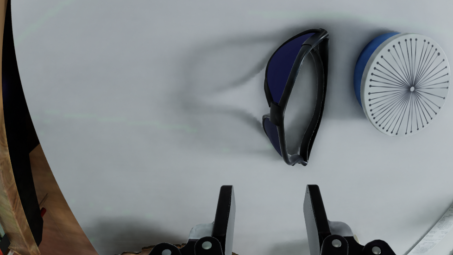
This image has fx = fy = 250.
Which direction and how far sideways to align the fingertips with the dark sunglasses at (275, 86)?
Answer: Roughly 7 mm to the right.
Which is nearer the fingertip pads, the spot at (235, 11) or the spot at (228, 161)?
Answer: My pick is the spot at (228, 161).
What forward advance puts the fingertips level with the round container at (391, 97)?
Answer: Still 83 mm.
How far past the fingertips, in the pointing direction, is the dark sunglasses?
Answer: 85 mm or so.
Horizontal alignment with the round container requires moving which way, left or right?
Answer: Pretty sure it's right.
